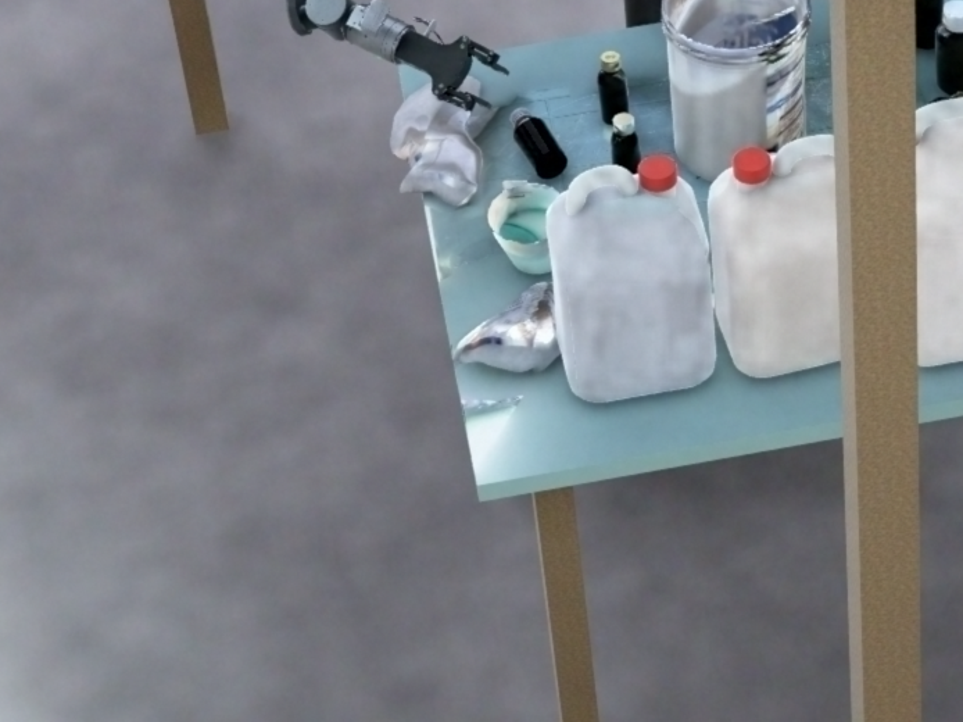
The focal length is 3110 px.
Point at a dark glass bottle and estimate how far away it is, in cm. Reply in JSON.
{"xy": [537, 136], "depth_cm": 427.6}
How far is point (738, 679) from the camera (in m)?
4.515
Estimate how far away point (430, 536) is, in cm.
477.1
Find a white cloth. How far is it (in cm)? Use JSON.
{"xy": [429, 149], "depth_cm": 431.1}
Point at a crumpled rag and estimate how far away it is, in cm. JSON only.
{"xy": [522, 335], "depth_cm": 398.4}
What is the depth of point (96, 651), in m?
4.642
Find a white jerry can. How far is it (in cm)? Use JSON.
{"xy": [648, 261], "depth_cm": 379.3}
